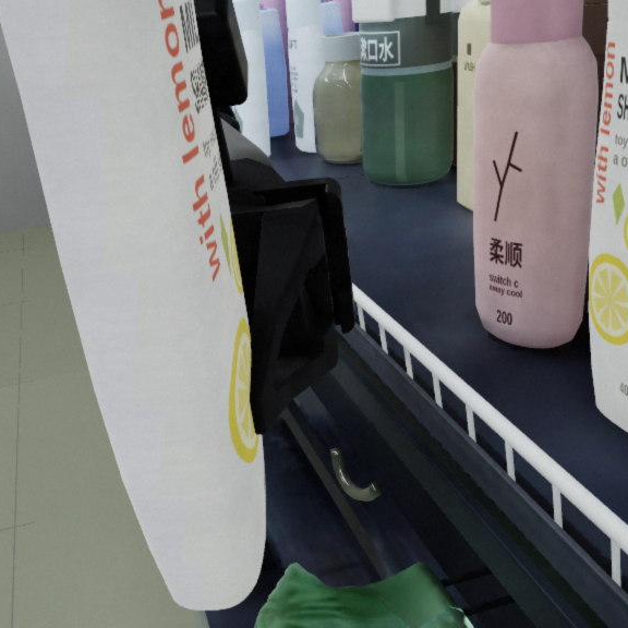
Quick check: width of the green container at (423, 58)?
About 8.3 centimetres across.

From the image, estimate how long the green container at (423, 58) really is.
14.6 centimetres or so.

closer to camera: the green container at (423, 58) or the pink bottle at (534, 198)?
the pink bottle

